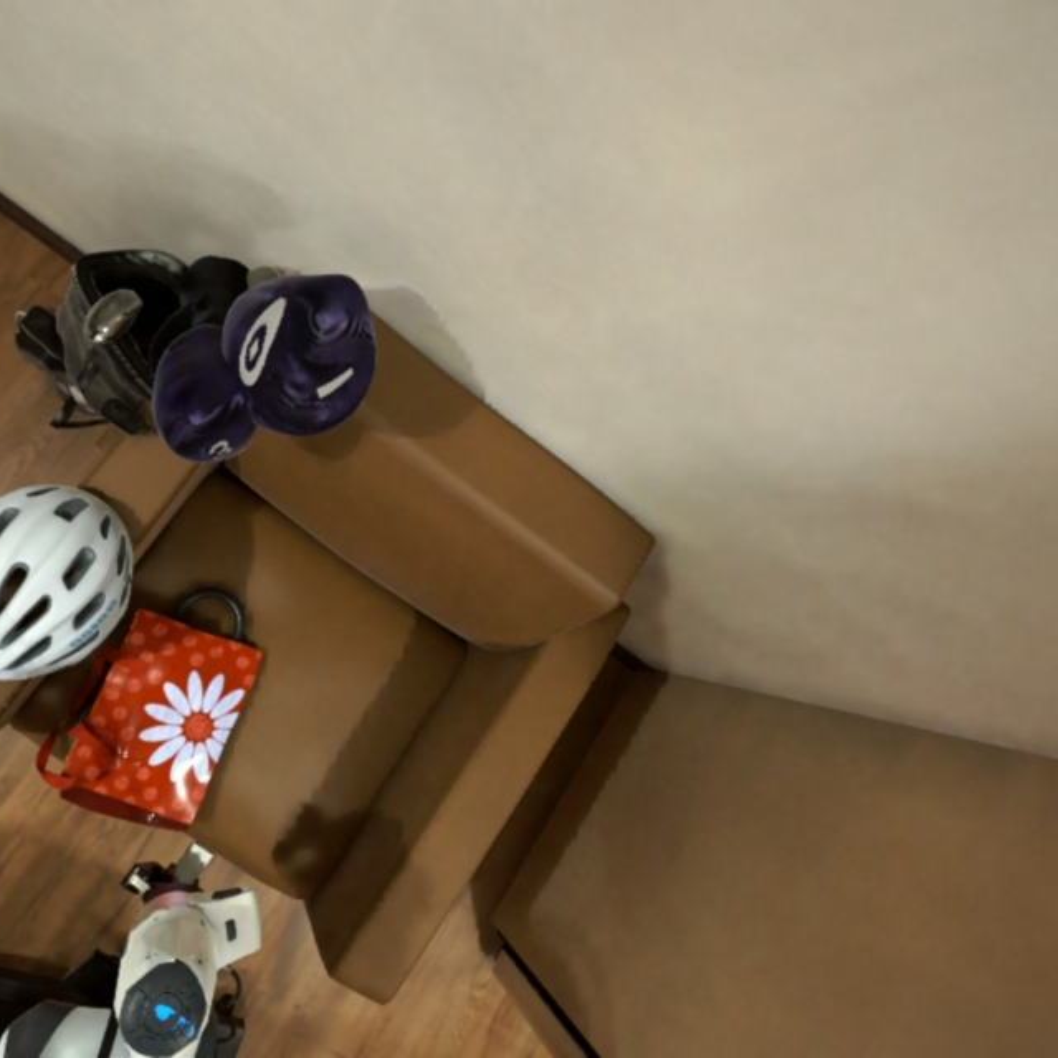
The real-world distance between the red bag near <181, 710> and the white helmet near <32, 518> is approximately 42.3 centimeters.
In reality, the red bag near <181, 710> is 22.6 centimeters wide.
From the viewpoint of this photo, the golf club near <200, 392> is 79.3 centimeters away.
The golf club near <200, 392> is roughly 8.5 centimeters across.
